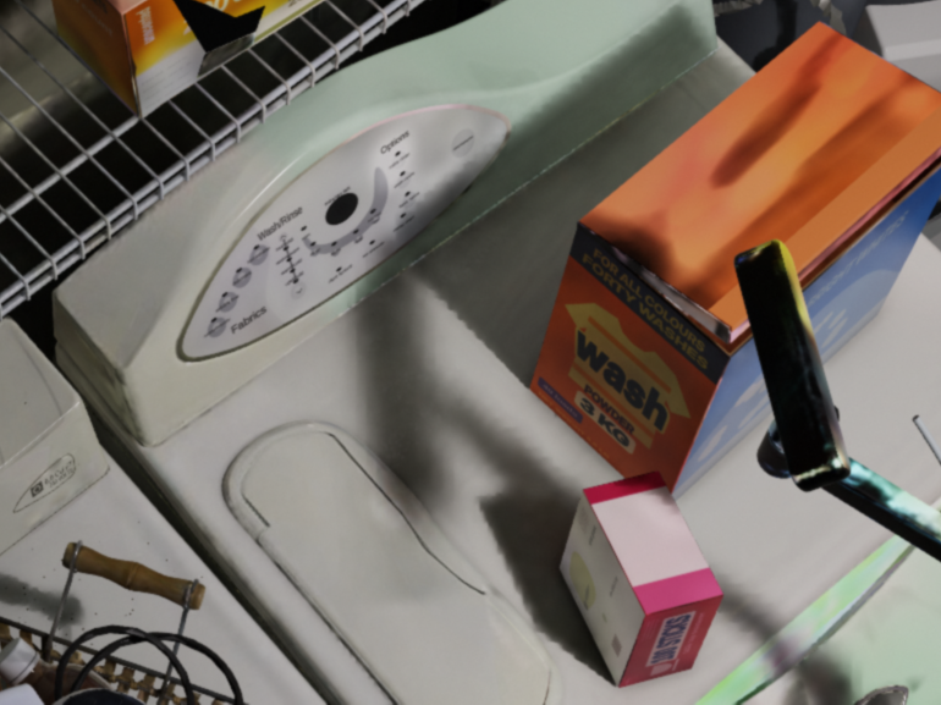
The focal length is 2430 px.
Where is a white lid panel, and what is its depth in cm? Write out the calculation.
Location: (319, 490)
Edge pixels: (334, 634), (447, 537)
Size in pixels = √((447 − 334)² + (634 − 537)²) = 149 px
Real size ≈ 12.2 cm
Distance = focal length × real size / size in pixels = 2430 × 12.2 / 149 = 199.0 cm
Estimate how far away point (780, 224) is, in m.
1.792
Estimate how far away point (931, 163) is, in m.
1.842
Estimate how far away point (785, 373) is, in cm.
156.1
